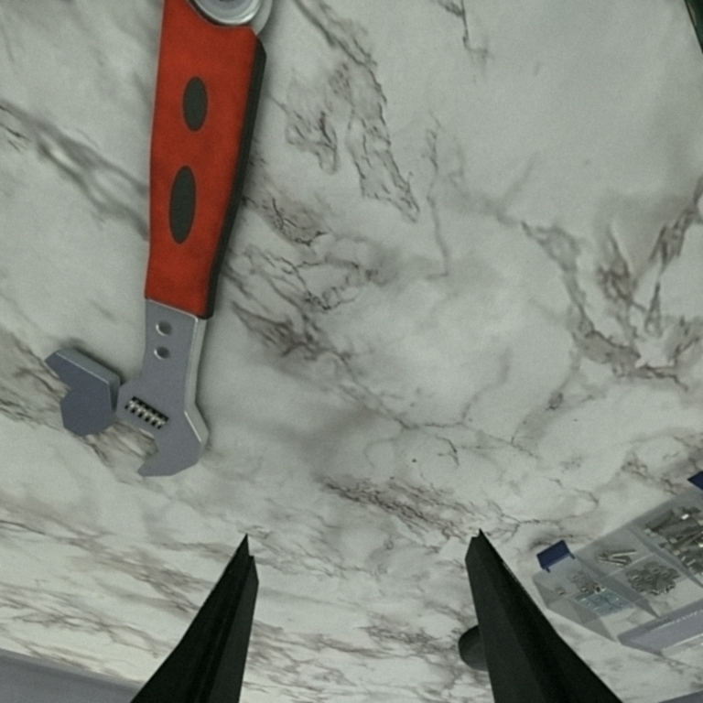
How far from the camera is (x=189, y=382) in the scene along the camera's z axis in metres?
0.139

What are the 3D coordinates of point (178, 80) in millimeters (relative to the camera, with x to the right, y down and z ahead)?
(-60, -94, 87)

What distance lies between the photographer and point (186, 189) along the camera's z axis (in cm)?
10.0

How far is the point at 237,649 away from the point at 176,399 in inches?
4.62

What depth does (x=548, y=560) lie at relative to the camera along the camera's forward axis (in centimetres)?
20.5

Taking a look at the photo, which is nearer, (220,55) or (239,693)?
(239,693)

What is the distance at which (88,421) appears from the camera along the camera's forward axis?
149 mm

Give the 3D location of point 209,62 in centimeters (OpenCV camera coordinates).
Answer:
(-4.8, -9.8, 8.6)

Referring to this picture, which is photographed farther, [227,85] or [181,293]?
[181,293]

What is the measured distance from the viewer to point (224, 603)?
6.1 cm

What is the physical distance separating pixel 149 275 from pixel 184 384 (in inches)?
2.30

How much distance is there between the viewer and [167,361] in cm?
13.3

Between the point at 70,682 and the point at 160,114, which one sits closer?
the point at 160,114

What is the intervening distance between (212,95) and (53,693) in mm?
612

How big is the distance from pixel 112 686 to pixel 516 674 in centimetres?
56.8

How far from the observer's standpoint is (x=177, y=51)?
0.277ft

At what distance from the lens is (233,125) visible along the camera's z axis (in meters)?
0.093
